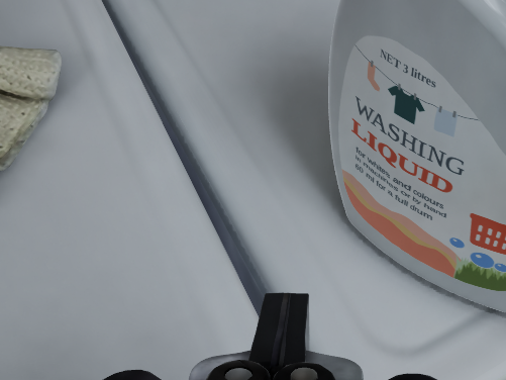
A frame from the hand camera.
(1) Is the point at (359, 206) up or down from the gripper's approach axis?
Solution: Down
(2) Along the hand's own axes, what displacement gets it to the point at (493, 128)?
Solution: Right by 85 mm, up by 26 mm, forward by 136 mm
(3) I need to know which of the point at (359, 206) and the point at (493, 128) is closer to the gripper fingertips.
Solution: The point at (493, 128)
